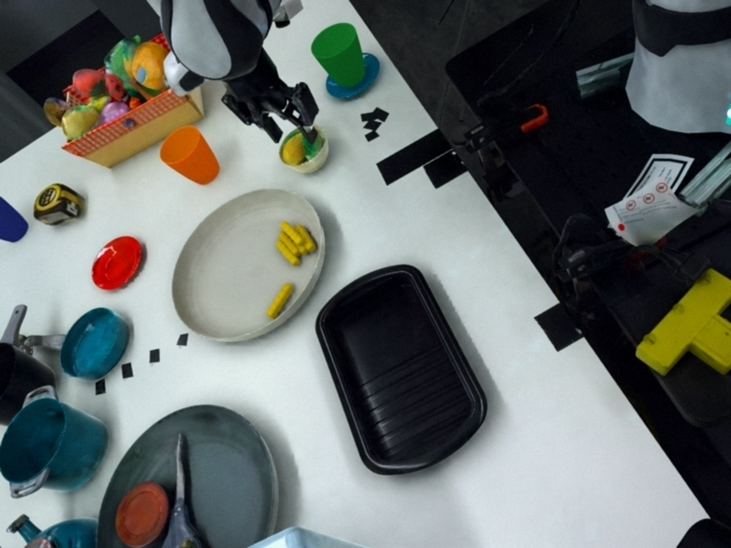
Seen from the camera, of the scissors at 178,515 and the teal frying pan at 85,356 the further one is the teal frying pan.
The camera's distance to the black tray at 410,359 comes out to 0.723 m.
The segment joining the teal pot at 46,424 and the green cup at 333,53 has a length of 0.723 m.
